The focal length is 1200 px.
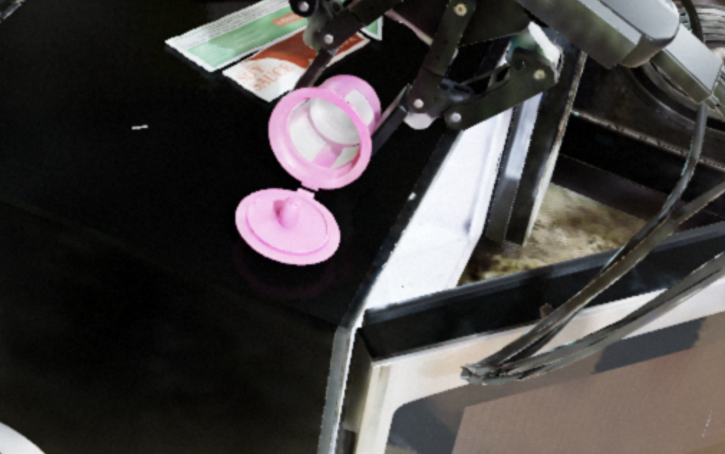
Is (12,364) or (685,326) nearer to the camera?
(685,326)

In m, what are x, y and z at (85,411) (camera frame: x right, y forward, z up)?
(-0.153, 0.660, -0.102)

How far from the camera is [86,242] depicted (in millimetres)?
566

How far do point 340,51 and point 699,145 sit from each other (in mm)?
243

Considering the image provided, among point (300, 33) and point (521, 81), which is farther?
point (300, 33)

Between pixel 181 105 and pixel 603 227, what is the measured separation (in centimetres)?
51.2

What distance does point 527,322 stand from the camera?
55.9 centimetres

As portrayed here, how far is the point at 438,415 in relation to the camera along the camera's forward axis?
582 millimetres

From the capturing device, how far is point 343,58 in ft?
2.257

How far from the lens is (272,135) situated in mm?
582

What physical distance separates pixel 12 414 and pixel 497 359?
322 millimetres

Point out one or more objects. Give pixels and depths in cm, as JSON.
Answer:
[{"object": "sachet", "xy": [211, 42], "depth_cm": 68.0}, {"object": "pink cup", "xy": [317, 131], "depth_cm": 61.0}]

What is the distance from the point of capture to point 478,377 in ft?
1.640

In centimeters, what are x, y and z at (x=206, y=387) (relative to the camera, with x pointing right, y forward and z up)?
(-7.9, 60.2, -8.1)

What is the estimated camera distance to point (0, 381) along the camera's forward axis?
26.58 inches

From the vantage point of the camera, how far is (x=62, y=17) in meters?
0.683

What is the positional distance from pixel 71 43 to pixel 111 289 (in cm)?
16.3

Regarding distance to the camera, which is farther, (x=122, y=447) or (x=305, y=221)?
(x=122, y=447)
